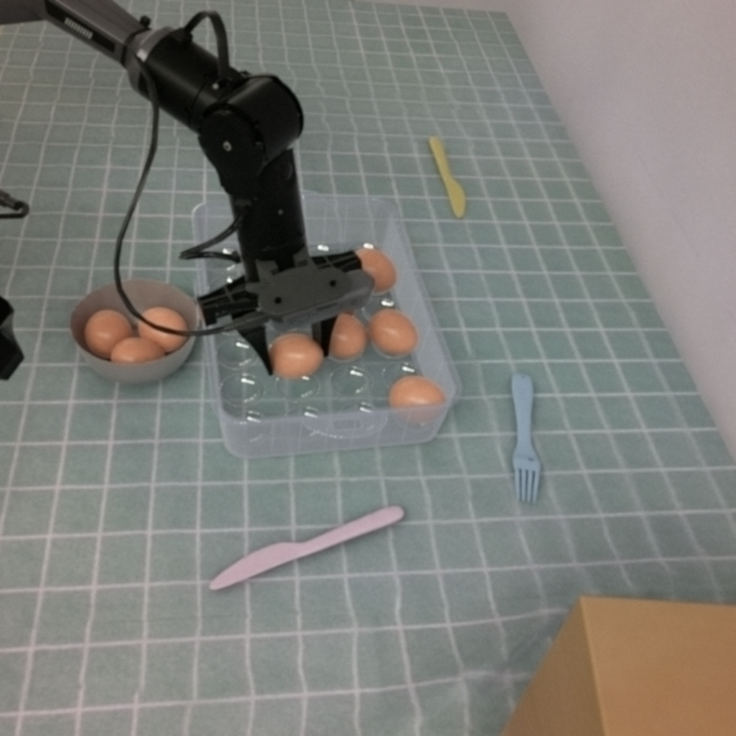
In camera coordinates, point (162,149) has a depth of 109.2 centimetres.
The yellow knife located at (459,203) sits 107.8 centimetres from the camera.
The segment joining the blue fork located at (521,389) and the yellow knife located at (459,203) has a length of 31.8 centimetres.
